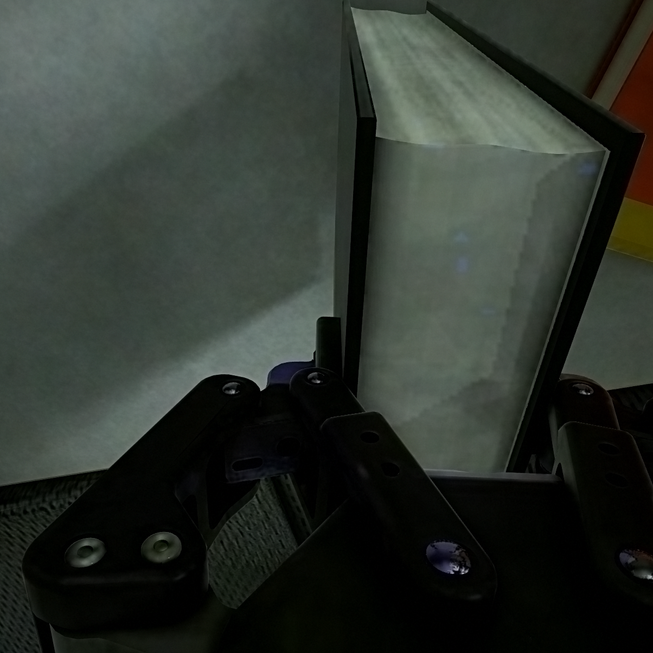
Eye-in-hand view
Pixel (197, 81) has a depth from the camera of 361 millimeters.
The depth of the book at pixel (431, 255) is 108 millimeters.
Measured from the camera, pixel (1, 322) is 469 millimeters away.
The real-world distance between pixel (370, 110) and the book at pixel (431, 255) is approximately 30 millimeters.
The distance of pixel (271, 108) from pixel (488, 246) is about 302 millimeters.
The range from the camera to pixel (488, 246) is 107 millimeters.
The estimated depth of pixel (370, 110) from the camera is 93 millimeters.
